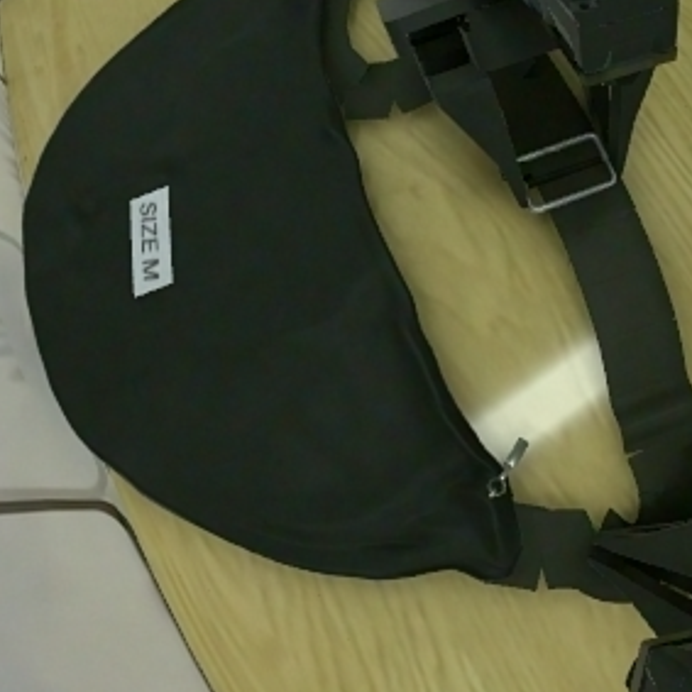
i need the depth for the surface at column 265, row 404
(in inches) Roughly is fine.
10 inches

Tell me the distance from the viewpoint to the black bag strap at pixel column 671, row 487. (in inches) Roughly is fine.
8 inches

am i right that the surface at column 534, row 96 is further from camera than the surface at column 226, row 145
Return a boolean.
False

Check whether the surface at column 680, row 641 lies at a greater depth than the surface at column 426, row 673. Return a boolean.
False

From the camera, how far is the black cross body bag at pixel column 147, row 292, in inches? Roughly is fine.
11 inches

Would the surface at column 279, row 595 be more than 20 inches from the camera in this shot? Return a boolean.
False

